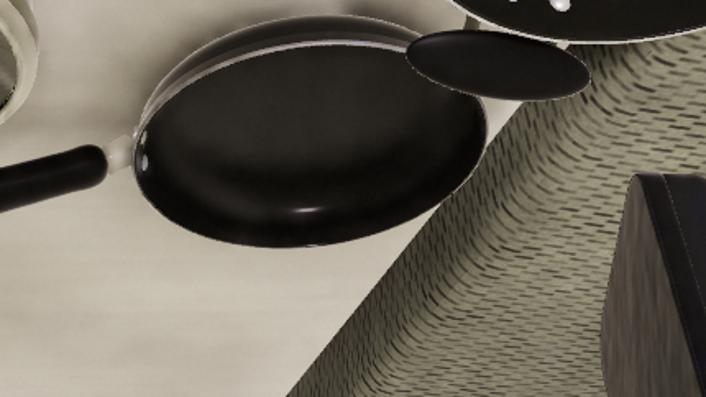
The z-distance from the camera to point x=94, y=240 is 0.973m.
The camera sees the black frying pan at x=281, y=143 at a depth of 0.903m.
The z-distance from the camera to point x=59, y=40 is 0.800m.
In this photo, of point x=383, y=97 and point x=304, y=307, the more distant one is point x=304, y=307.
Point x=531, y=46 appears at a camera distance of 0.702m.
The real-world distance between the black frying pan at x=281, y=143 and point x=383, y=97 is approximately 0.071m.
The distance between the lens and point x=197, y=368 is 1.145m.
